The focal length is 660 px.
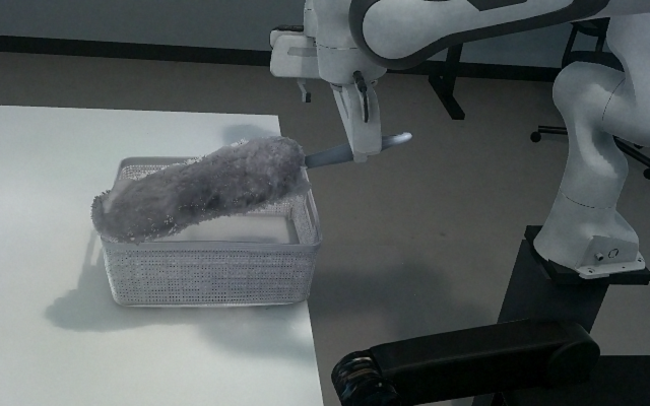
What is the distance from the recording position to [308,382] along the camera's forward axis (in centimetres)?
94.9

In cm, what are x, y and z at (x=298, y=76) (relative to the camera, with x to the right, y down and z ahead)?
(-4.9, -23.0, 120.0)

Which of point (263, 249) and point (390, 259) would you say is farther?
point (390, 259)

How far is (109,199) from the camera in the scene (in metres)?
0.87

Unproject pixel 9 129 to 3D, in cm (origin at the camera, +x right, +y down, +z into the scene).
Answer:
(-72.4, -16.9, 151.8)

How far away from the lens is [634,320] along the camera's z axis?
92.43 inches

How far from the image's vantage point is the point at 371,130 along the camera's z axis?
794mm

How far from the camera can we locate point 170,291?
1.04 m

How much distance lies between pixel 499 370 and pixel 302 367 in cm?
55.3

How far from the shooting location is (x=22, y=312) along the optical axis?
1015 millimetres

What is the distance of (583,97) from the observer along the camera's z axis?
120.7 centimetres

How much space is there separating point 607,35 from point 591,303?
22.00 inches

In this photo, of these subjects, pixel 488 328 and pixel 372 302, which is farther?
pixel 372 302

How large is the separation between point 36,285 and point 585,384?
112.0 centimetres

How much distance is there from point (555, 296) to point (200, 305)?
2.419ft

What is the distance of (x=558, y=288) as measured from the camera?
1.35m

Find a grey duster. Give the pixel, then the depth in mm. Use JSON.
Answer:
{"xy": [198, 184], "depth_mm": 850}

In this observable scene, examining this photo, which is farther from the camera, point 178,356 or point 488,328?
point 488,328
